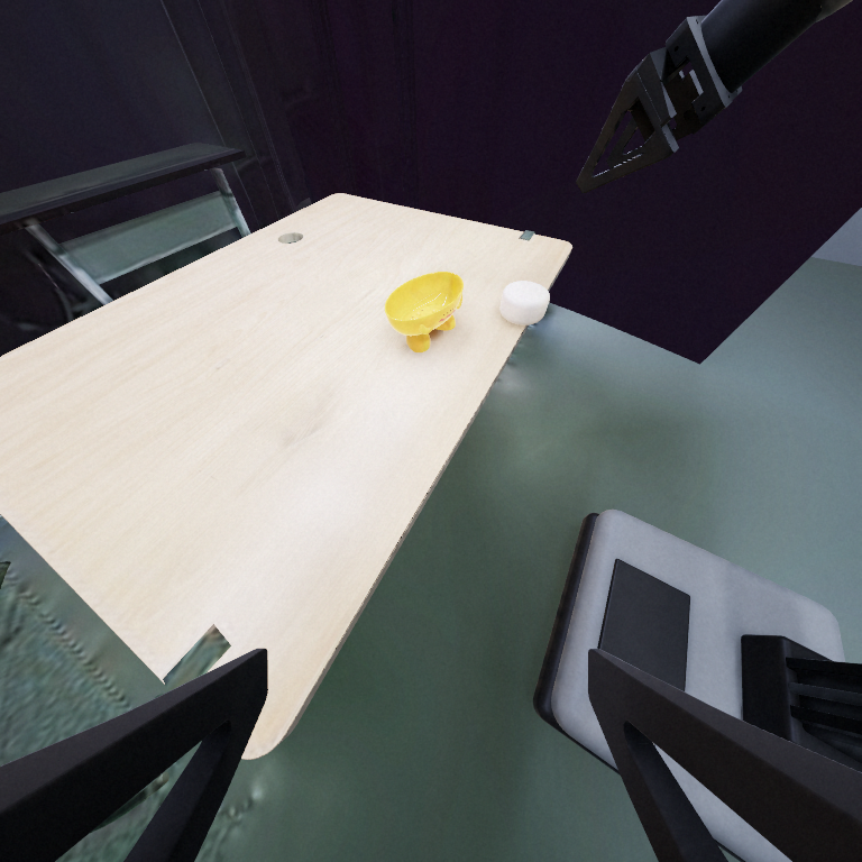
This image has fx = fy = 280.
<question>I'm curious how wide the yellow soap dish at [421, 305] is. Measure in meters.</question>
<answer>~0.08 m.</answer>
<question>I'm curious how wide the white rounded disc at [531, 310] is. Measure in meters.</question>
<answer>~0.06 m.</answer>
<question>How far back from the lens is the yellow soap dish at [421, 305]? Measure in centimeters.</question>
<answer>~40 cm.</answer>
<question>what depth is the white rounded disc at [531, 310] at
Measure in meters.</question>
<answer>~0.39 m.</answer>
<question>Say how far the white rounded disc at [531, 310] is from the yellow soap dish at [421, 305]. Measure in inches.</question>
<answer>~6 in.</answer>
